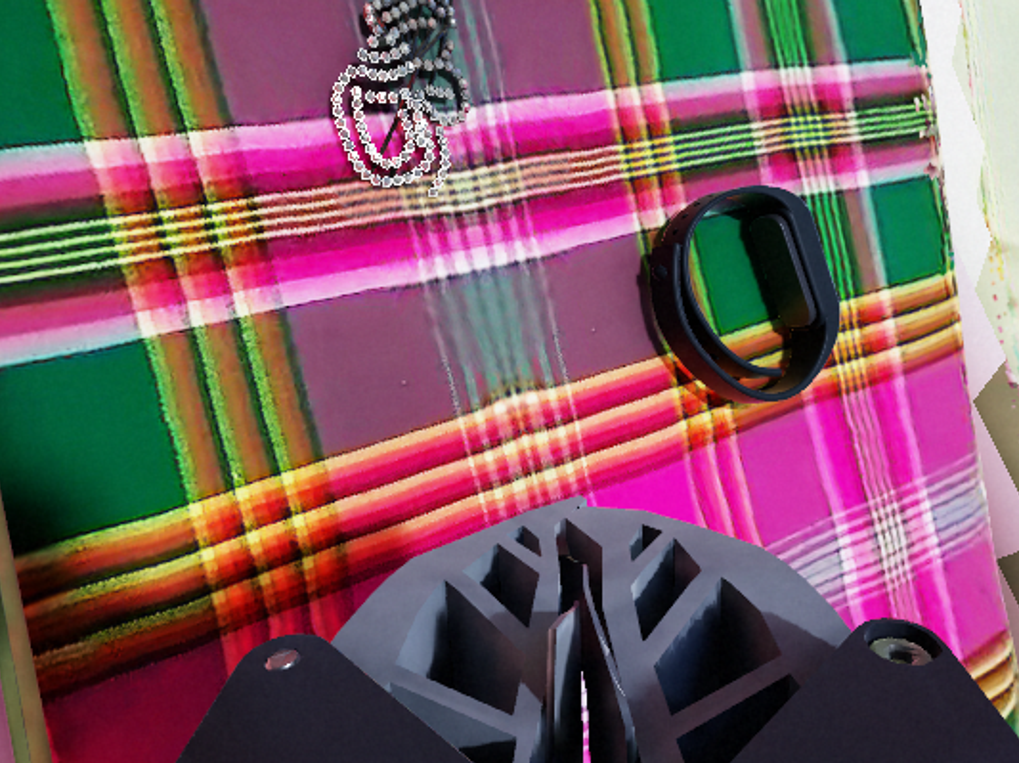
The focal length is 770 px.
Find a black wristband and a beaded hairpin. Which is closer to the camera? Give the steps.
Black wristband: pixel (802, 312), depth: about 23.9 cm
Beaded hairpin: pixel (413, 64), depth: about 19.0 cm
Depths: 19.0 < 23.9
Answer: beaded hairpin
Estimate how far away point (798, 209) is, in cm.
23.2
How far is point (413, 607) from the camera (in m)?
0.081
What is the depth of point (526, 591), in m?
0.093
